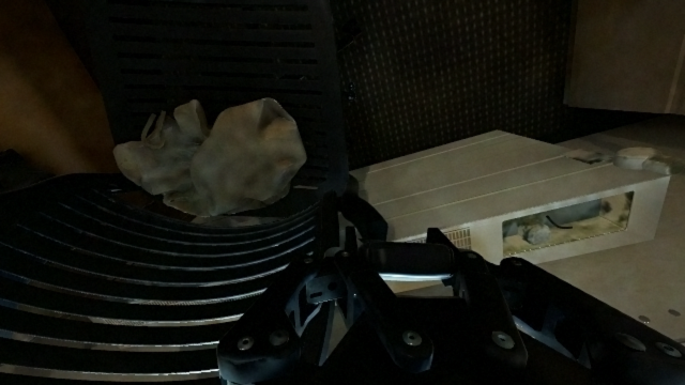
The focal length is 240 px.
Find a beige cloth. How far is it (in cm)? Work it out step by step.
Pixel: (226, 169)
Edges: (199, 102), (221, 213)
Apparent size = √((221 − 199)² + (213 − 102)²) = 113 px
Actual size ≈ 22.1 cm
Depth = focal length × actual size ÷ apparent size = 240 × 22.1 ÷ 113 = 46.9 cm
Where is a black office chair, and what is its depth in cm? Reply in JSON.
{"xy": [247, 78], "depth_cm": 45.5}
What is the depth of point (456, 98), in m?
0.86
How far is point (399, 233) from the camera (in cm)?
42.0
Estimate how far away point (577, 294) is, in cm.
9.1
